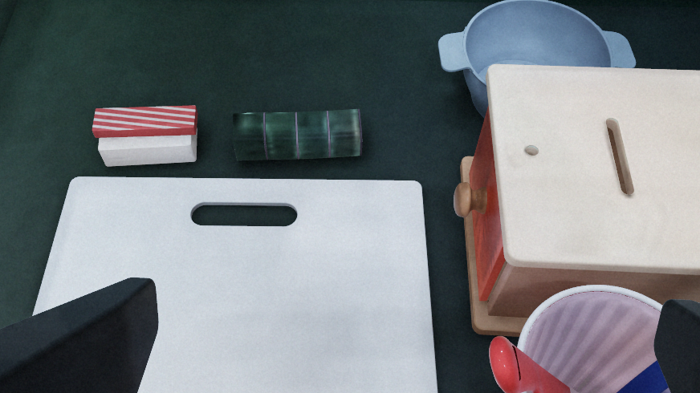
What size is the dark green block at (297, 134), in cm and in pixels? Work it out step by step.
Physical size ≈ 10.1 cm
Endpoints: (232, 137), (361, 132)
Size in pixels = sqrt((361 - 232)^2 + (137 - 132)^2) = 129 px
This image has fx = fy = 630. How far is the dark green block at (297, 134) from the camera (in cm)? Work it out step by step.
Distance from the camera = focal length * physical size / size in pixels = 630 * 10.1 / 129 = 49.3 cm
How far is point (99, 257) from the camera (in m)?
0.463
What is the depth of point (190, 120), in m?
0.496
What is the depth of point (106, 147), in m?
0.495
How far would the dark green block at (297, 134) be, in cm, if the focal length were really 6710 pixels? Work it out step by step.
Distance from the camera = focal length * physical size / size in pixels = 6710 * 10.1 / 129 = 525.4 cm
